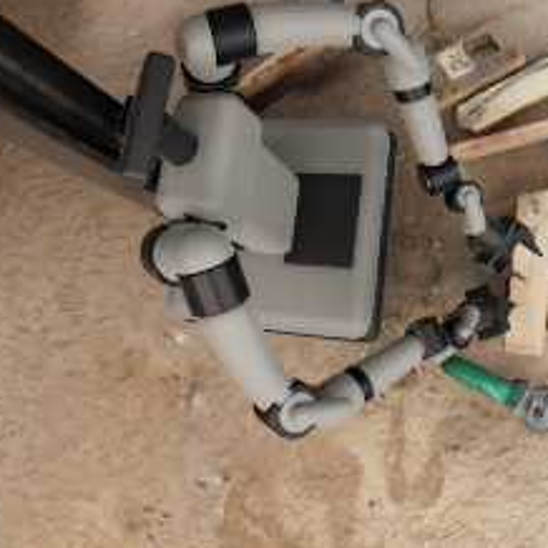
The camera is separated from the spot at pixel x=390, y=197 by 4 ft.
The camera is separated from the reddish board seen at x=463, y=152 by 4 ft.
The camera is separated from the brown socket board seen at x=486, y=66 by 4 ft.
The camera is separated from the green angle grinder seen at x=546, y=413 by 4 ft.
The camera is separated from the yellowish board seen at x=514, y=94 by 4 ft.
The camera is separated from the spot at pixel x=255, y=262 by 4 ft.
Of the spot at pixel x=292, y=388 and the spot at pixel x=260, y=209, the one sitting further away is the spot at pixel x=260, y=209.
